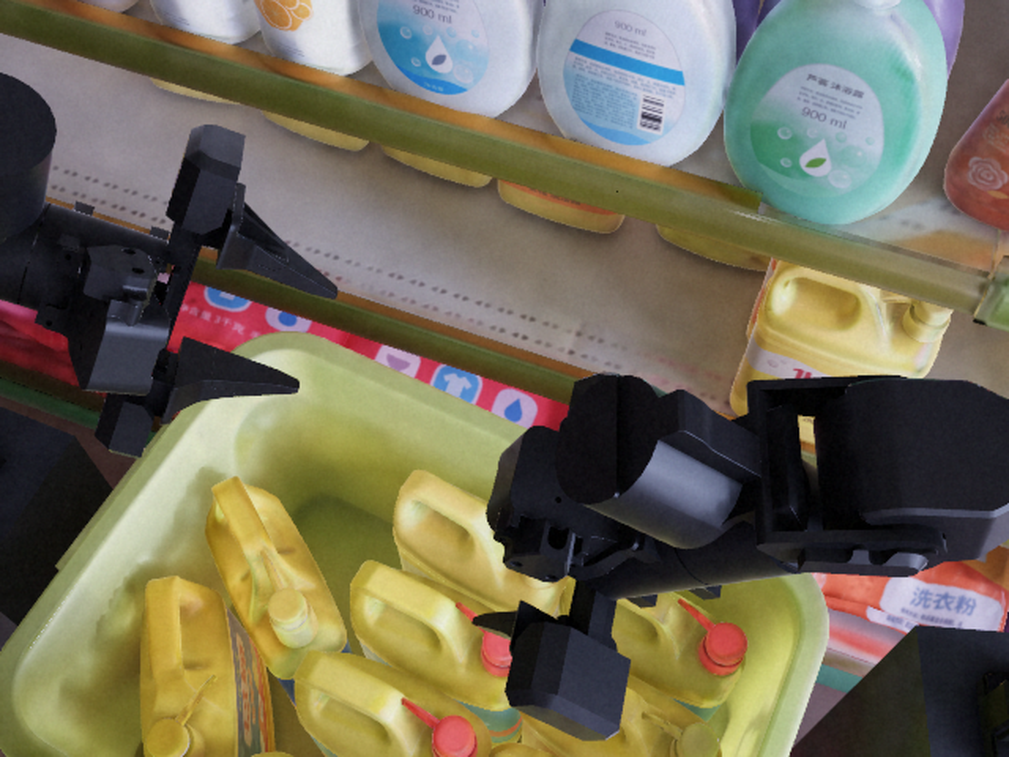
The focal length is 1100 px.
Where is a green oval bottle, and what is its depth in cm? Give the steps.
Location: (798, 81)
Edge pixels: (724, 111), (942, 111)
Span in the image = 942 - 724 = 218 px
Physical span ≈ 14.3 cm
Distance = focal length * physical span / span in the image = 1100 * 14.3 / 218 = 72.2 cm
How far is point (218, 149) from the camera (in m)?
0.561
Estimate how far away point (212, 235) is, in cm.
57.9
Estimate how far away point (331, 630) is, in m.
0.850
